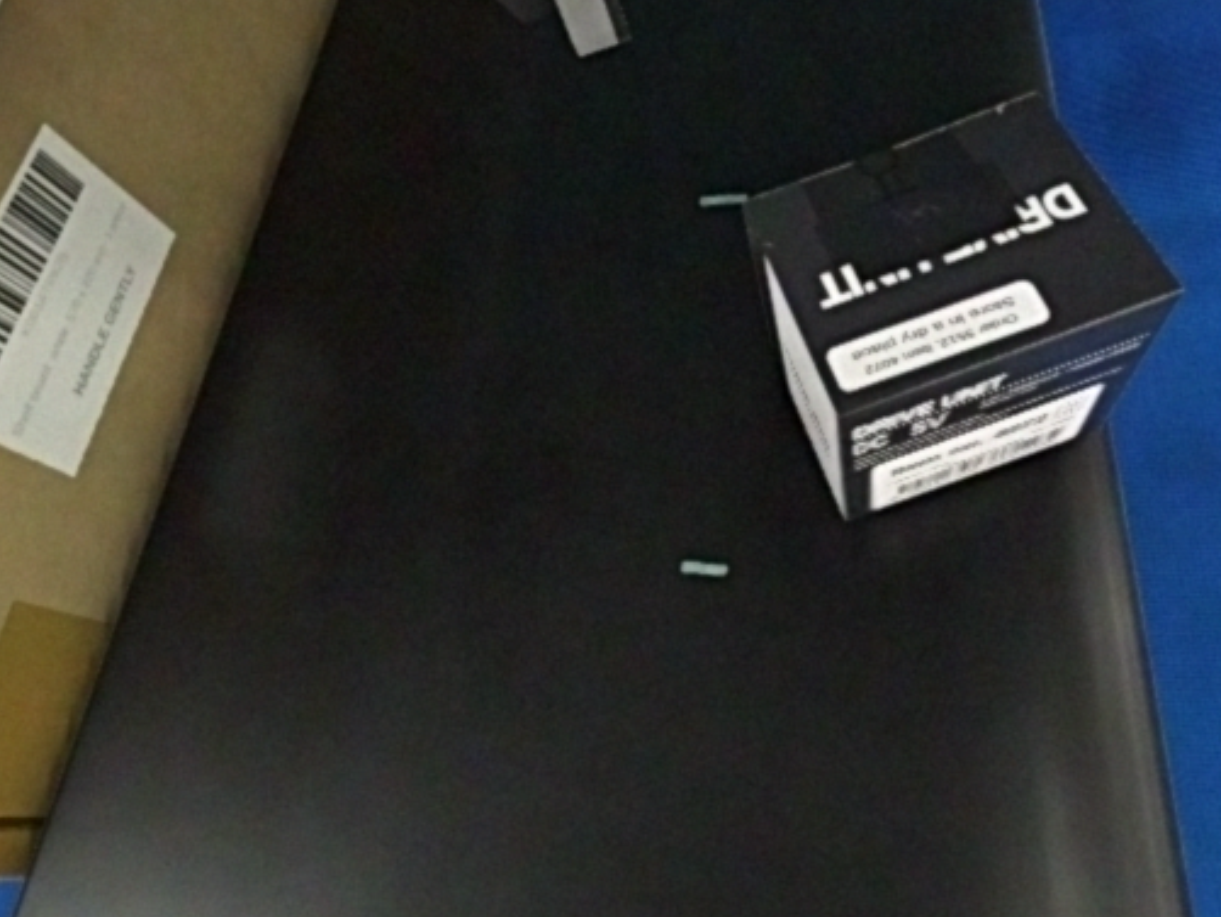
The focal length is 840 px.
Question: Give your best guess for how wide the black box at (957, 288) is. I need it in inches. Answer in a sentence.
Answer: It's about 2.6 in across.

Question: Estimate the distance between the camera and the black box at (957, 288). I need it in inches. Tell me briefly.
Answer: 5.4 in from the camera.

